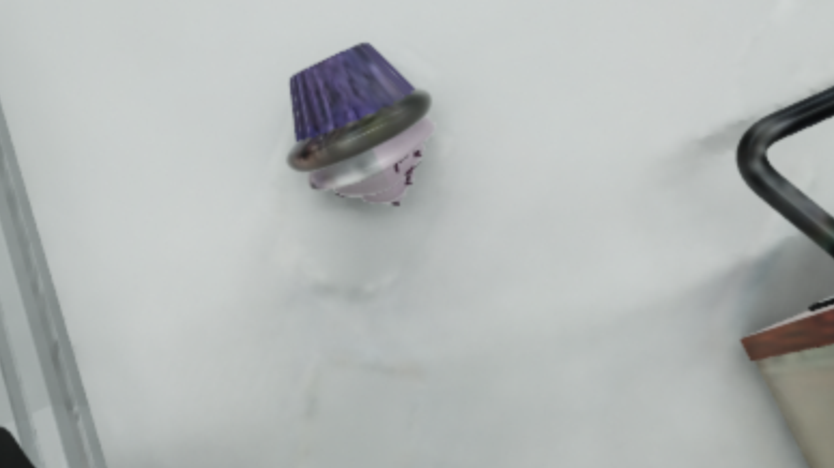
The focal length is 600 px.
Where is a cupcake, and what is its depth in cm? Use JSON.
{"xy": [377, 138], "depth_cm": 18.7}
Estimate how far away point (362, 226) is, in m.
0.23
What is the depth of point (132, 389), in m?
0.22
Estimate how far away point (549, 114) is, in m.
0.23
